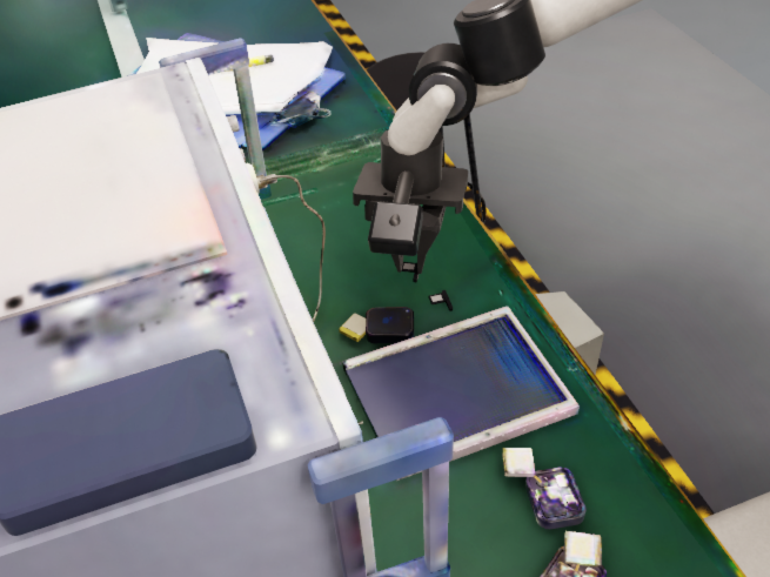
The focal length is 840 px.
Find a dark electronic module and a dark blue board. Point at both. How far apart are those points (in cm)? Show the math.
Dark electronic module: pixel (571, 575), depth ≈ 64.7 cm
Dark blue board: pixel (401, 380), depth ≈ 79.8 cm
Offset in the image plane ≈ 18.1 cm
Depth offset = 79.8 - 64.7 = 15.1 cm
Straight-line distance = √(offset in the image plane² + depth offset²) = √(18.1² + 15.1²) = 23.6 cm
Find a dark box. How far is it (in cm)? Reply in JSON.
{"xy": [98, 423], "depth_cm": 43.0}
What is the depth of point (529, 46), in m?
0.67
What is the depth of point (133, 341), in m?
0.49
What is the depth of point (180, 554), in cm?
45.7
